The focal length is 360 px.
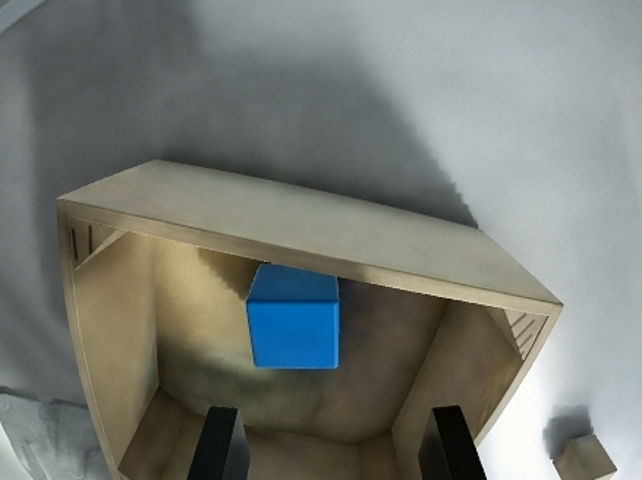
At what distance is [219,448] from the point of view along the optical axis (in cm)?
6.4

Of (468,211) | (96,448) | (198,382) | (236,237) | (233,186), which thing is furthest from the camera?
(96,448)

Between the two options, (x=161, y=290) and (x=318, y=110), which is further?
(x=161, y=290)

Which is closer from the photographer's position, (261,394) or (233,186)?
(233,186)

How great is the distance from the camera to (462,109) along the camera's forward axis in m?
0.119

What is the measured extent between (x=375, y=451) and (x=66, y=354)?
17.9cm

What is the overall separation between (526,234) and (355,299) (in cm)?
7.9

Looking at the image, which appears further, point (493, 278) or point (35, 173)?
point (35, 173)

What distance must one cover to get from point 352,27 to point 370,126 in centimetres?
3.7

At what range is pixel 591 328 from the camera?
15.4 cm

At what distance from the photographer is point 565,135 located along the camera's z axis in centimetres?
12.1

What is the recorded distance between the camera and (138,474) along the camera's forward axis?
116mm

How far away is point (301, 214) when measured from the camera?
97mm

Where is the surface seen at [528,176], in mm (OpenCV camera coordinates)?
(84, -26, 127)

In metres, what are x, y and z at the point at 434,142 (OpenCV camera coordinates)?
(0.042, -0.036, 0.124)

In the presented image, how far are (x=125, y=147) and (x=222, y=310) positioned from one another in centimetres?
7.8

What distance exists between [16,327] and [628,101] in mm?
346

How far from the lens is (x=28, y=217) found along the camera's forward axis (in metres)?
0.134

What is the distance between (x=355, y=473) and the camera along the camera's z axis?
0.502ft

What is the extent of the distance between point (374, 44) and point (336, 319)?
9.5 cm

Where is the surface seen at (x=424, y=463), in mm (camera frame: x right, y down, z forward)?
(26, 56, 76)

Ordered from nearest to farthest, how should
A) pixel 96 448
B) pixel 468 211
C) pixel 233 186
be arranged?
pixel 233 186
pixel 468 211
pixel 96 448

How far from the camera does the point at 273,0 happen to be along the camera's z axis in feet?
0.350
